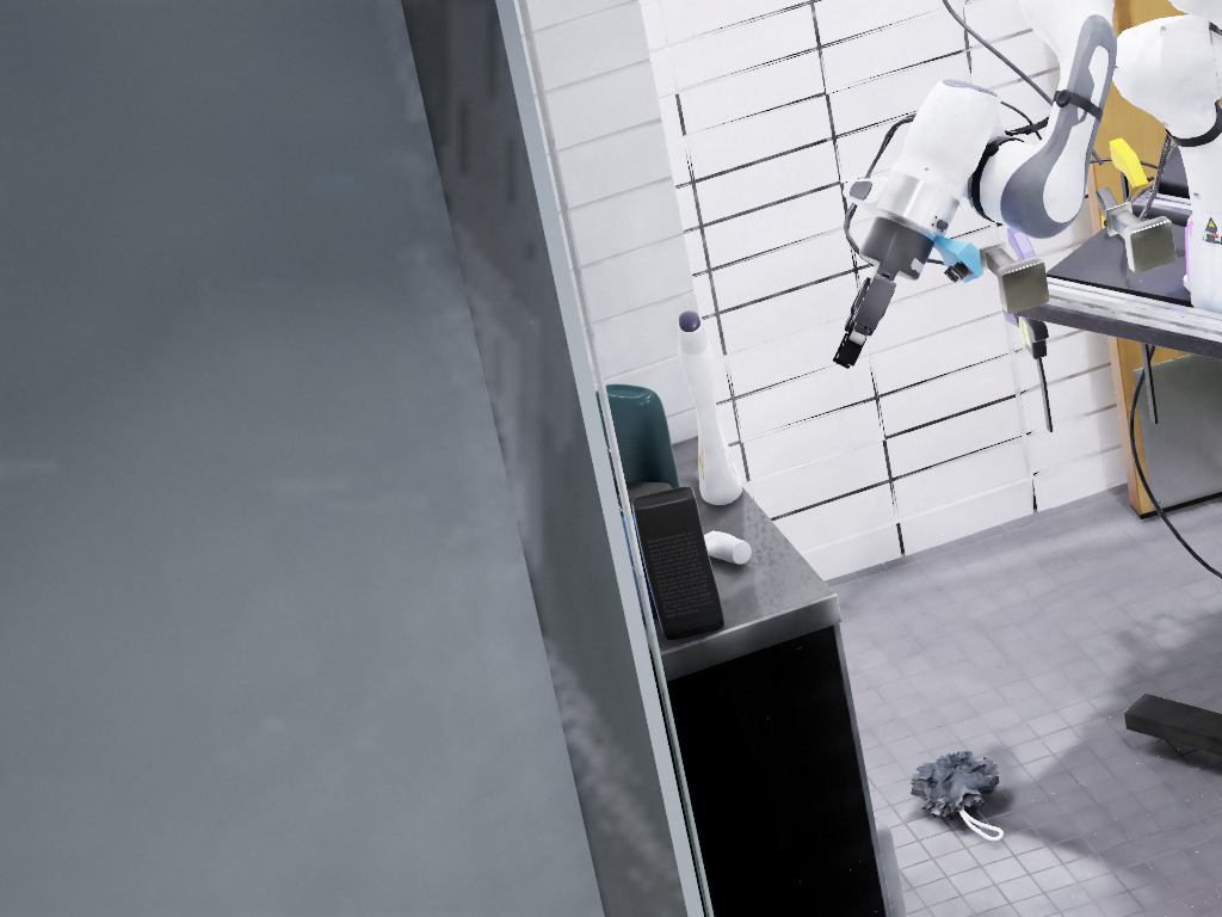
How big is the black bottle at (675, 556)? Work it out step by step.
Real size ~ 14.7 cm
Opposite edges: (660, 492), (691, 618)
Size in the image = sqrt((691 - 660)**2 + (618 - 492)**2) = 130 px
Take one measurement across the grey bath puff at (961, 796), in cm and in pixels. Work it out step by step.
Real size ~ 9.9 cm
Opposite edges: (951, 820), (977, 759)
Size in the image = sqrt((977 - 951)**2 + (820 - 759)**2) = 66 px
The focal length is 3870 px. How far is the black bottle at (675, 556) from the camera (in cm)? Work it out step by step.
Depth = focal length * real size / size in the image = 3870 * 14.7 / 130 = 437.6 cm
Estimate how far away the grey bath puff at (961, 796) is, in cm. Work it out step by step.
Depth = focal length * real size / size in the image = 3870 * 9.9 / 66 = 580.5 cm
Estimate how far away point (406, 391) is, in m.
4.499
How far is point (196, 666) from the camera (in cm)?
455.7
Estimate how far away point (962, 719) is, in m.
5.696
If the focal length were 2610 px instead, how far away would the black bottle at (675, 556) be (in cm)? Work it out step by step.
Depth = focal length * real size / size in the image = 2610 * 14.7 / 130 = 295.1 cm
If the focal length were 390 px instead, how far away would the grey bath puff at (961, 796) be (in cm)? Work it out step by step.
Depth = focal length * real size / size in the image = 390 * 9.9 / 66 = 58.5 cm
